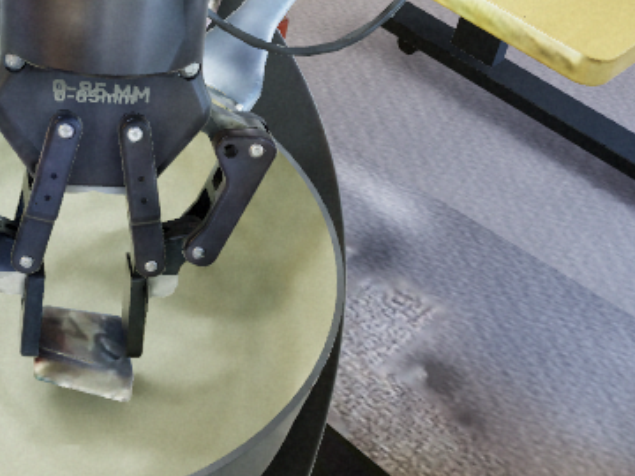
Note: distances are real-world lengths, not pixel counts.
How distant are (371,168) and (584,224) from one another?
13.03 inches

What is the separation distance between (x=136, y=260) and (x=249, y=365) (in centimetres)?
9.3

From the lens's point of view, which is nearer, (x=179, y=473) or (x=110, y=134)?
(x=110, y=134)

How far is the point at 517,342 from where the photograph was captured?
5.572 feet

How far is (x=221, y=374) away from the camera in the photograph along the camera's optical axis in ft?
1.784

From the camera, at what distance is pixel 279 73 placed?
2.400ft

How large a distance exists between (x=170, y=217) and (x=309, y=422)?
0.425 feet

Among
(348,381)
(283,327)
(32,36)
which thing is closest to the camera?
(32,36)

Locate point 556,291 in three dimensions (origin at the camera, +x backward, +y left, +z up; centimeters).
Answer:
(-179.0, -33.6, -7.5)

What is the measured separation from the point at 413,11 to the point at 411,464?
934 mm

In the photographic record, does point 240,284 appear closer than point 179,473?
No

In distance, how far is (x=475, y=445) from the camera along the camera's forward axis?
1551mm

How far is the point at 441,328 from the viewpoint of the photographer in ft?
5.543

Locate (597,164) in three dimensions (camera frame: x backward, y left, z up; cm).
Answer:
(-203.8, -44.7, 11.8)

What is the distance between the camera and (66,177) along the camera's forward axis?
1.488 feet

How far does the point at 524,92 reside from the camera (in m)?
2.043

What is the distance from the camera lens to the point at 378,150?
1.955 metres

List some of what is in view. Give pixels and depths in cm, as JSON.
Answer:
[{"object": "small rectangular box", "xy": [90, 351], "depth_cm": 50.0}]
